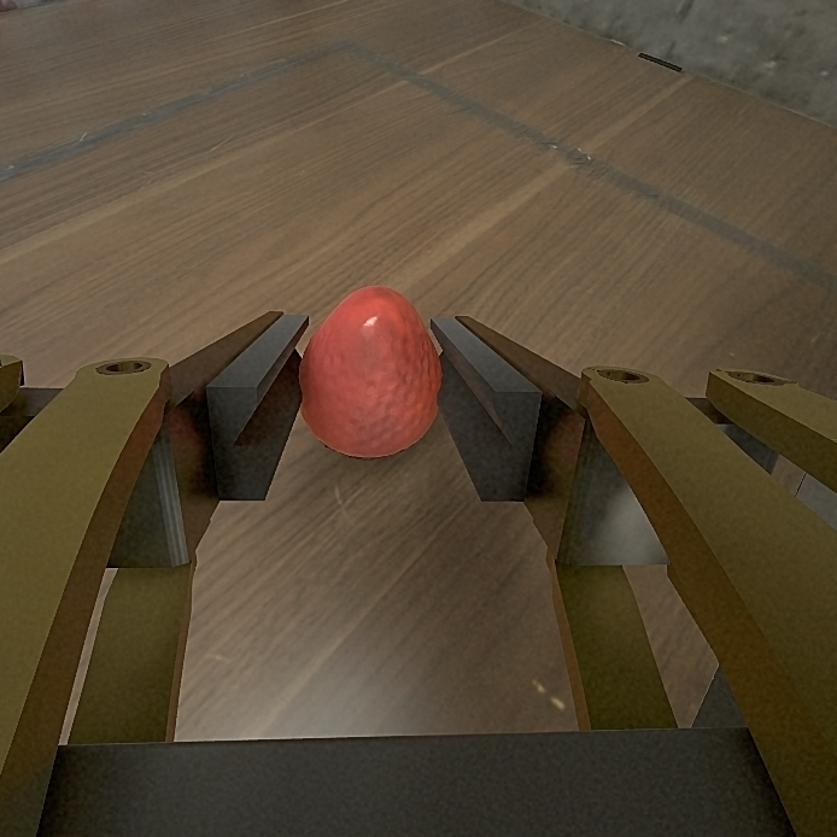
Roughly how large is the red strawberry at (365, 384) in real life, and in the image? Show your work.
True size ≈ 4.3 cm
Edges: (314, 436), (425, 325)
Size in pixels = √((425 - 314)² + (436 - 325)²) = 157 px
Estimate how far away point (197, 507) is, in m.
0.061
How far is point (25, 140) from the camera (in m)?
0.312
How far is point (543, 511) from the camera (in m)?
0.066
